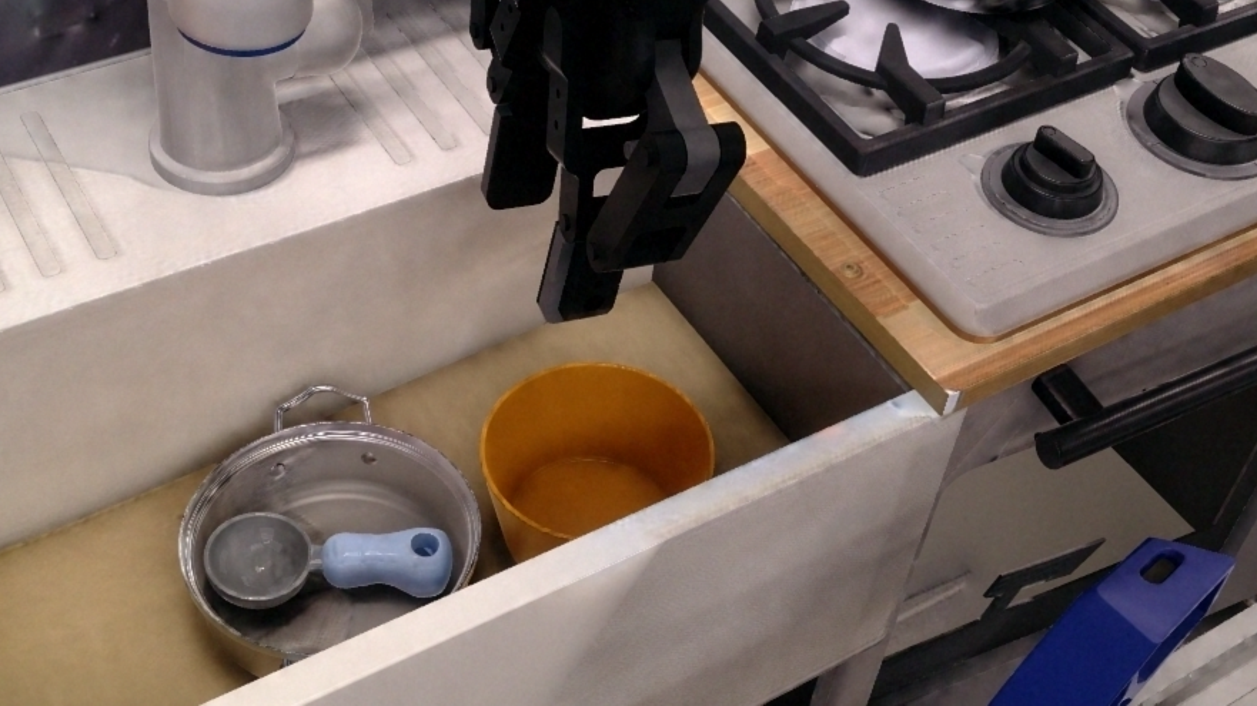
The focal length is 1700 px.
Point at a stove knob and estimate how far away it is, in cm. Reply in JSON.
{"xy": [1213, 103], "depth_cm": 62.1}
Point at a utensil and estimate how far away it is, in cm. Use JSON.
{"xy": [274, 566], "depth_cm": 58.7}
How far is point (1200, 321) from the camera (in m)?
0.676
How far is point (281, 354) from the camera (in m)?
0.613
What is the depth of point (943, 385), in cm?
55.2
